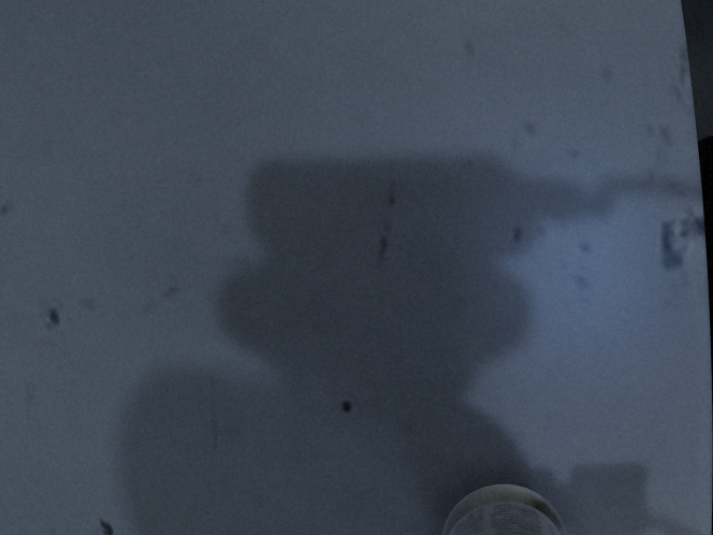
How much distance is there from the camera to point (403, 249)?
0.229 meters

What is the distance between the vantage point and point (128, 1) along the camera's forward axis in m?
0.244

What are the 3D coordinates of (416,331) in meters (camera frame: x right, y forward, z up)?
(0.020, 0.229, -0.021)

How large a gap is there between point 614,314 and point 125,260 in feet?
0.567

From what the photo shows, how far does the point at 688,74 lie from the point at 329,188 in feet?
0.418

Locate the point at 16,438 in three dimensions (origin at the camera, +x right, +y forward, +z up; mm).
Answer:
(-142, 260, -67)

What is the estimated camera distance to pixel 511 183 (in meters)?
0.222

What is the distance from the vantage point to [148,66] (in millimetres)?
243

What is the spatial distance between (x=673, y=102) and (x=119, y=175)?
19.6 centimetres

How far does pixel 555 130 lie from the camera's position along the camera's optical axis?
218 mm

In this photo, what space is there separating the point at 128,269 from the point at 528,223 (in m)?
0.142

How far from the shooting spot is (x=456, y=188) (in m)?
0.225

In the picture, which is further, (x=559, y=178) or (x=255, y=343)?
(x=255, y=343)

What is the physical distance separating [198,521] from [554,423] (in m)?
0.136

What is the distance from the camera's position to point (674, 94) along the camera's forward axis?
211 millimetres

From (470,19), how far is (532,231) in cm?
7.4

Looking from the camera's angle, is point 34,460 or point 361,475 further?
point 34,460

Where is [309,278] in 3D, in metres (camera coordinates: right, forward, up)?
(-0.016, 0.235, -0.004)

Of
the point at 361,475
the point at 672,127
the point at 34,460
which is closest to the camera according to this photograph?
the point at 672,127

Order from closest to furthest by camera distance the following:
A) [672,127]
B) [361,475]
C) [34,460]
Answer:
[672,127] < [361,475] < [34,460]

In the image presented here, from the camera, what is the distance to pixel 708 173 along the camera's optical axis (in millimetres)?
601

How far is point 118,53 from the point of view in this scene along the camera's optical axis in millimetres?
245

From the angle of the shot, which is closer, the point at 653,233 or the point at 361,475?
the point at 653,233
